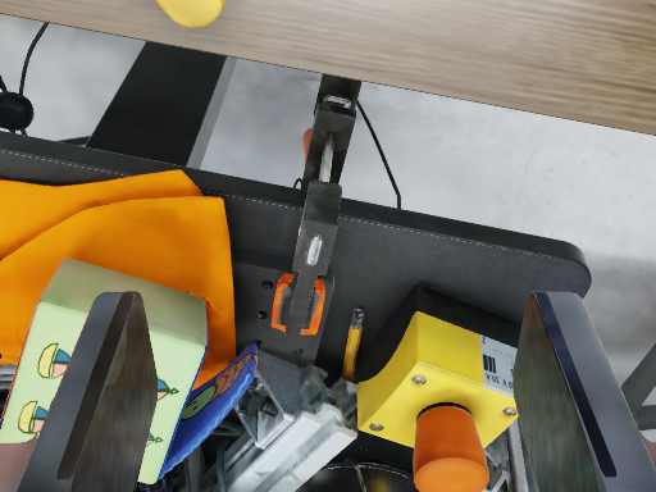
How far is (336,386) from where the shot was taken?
0.449 metres

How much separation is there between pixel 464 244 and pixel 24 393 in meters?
0.231

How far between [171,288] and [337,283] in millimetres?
94

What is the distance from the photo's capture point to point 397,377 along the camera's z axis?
0.386 m

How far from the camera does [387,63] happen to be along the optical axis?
0.326 m

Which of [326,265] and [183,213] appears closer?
[326,265]

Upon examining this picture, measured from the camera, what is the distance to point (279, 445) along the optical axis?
434 mm

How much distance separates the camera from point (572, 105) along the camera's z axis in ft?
1.097

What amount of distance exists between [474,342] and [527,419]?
295mm

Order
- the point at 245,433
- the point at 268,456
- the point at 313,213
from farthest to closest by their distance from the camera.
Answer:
the point at 245,433 > the point at 268,456 > the point at 313,213

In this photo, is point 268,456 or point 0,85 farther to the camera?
point 0,85

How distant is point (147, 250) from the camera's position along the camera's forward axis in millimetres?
381

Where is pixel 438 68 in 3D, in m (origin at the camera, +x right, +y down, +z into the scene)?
(0.051, -0.081, 0.327)

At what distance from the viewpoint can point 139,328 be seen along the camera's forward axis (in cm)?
10.6

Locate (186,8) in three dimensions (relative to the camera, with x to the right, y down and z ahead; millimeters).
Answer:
(-58, -97, 291)

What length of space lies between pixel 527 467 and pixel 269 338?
0.200m

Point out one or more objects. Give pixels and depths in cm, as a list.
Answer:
- black clamp (332, 109): 39.6 cm
- pencil (351, 361): 44.7 cm

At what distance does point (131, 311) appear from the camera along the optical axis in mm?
102
